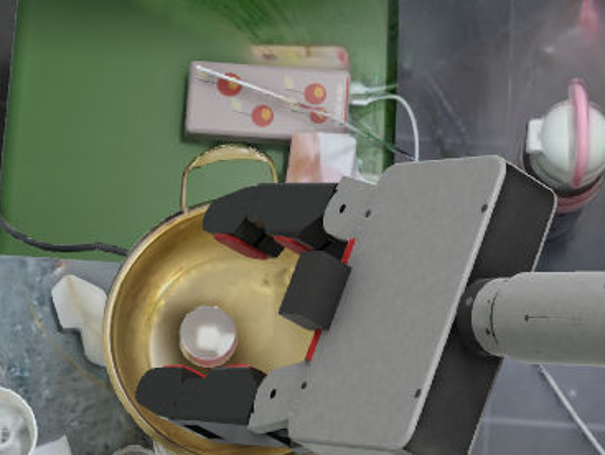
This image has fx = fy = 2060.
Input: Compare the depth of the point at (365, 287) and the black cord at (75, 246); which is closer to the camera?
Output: The point at (365, 287).
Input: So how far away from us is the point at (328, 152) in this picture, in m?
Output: 1.75 m.
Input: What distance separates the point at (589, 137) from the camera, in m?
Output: 1.85 m.
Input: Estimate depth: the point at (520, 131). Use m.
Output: 2.13 m.
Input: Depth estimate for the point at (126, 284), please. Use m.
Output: 1.44 m.
